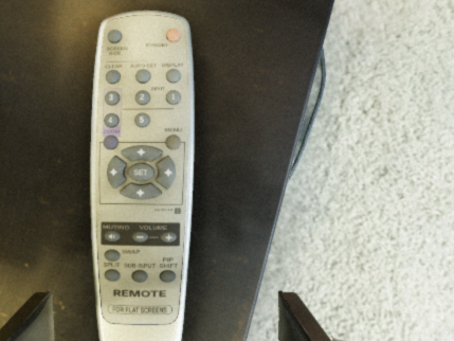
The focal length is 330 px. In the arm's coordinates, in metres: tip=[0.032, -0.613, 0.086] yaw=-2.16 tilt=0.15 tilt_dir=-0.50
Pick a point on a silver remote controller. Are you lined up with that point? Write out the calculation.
Silver remote controller: pixel (143, 99)
Spot straight below the gripper: (168, 296)
Offset right in the picture ≈ -0.012 m
Offset up in the picture ≈ 0.086 m
Picture right, in the arm's axes = (cos(yaw), sin(yaw)) = (cos(-2.16), sin(-2.16)) = (-0.556, -0.831)
Picture up, in the arm's axes = (-sin(yaw), cos(yaw)) = (0.831, -0.556)
Move = offset right × picture right + offset up × picture up = -0.012 × (-0.556, -0.831) + 0.086 × (0.831, -0.556) = (0.078, -0.038) m
New position = tip + move = (0.032, -0.613) + (0.078, -0.038) = (0.110, -0.651) m
Length of the move = √(0.078² + (-0.038)²) = 0.087 m
Lined up (within 0.02 m)? 0.087 ≥ 0.02, so no
